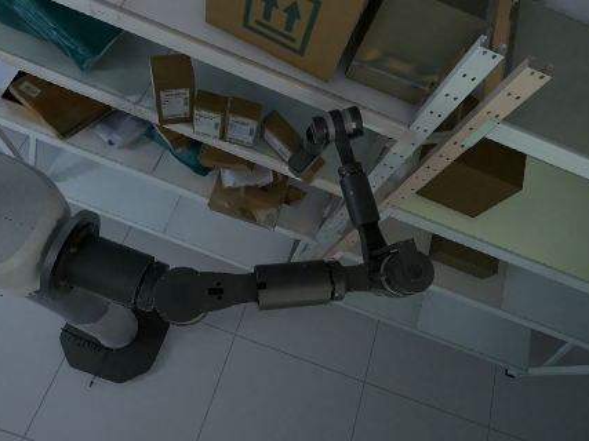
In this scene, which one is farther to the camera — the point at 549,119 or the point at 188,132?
the point at 188,132

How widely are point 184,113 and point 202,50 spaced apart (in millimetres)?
299

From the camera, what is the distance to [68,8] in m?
1.151

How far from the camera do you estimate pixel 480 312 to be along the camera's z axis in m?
2.633

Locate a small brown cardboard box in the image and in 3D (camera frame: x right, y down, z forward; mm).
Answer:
(213, 124), at (-229, -269, 1210)

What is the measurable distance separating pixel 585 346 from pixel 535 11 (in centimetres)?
149.2

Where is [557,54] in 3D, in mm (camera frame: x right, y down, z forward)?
(603, -381, 1016)

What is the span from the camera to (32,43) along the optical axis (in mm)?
1258

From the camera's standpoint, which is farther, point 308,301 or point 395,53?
point 395,53

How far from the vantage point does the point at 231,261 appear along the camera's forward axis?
2.394 meters

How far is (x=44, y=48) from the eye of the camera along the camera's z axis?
1.261 m

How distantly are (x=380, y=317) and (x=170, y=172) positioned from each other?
1.445 metres

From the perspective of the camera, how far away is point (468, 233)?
1.368 meters

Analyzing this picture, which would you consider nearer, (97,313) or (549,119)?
(549,119)

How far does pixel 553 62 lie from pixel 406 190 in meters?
0.448

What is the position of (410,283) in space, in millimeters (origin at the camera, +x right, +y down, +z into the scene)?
(196, 107, 744)

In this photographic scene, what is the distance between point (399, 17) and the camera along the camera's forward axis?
0.828 m

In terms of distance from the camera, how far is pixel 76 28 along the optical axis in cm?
115.6
